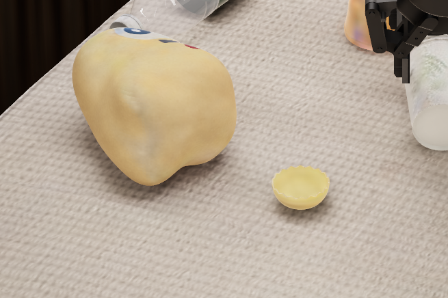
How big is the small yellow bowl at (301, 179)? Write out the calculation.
True span ≈ 4.7 cm
Opposite edges: (272, 187), (328, 187)
Span in the image = 328 - 272 = 56 px
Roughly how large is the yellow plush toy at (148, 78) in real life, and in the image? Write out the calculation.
True span ≈ 13.8 cm
Opposite edges: (125, 27), (189, 165)
Span in the image = √((189 - 125)² + (165 - 27)²) = 152 px
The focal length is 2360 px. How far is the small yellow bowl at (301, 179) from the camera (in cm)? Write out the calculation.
Depth = focal length · true span / span in the image = 2360 · 4.7 / 56 = 198.1 cm
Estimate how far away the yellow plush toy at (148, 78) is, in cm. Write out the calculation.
Depth = focal length · true span / span in the image = 2360 · 13.8 / 152 = 214.3 cm
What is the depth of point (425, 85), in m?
2.032
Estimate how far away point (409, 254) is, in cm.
191.0
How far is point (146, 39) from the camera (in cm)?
202.4
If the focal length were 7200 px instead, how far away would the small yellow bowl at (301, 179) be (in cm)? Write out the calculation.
Depth = focal length · true span / span in the image = 7200 · 4.7 / 56 = 604.3 cm
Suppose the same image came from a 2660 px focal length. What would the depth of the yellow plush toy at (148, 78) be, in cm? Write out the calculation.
Depth = focal length · true span / span in the image = 2660 · 13.8 / 152 = 241.5 cm
